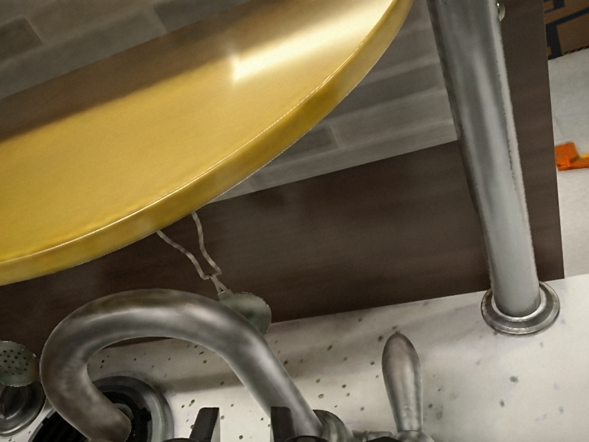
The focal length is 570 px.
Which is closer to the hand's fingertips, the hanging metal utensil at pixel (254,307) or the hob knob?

the hanging metal utensil

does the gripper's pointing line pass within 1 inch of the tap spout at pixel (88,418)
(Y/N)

N

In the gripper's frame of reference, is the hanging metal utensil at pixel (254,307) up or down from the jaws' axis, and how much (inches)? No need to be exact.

up: 1 inch

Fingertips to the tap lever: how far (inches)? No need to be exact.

6 inches

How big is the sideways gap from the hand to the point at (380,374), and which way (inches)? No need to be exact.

right: 3 inches

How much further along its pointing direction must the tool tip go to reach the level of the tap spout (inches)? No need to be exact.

3 inches

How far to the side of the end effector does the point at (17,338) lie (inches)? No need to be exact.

left: 8 inches

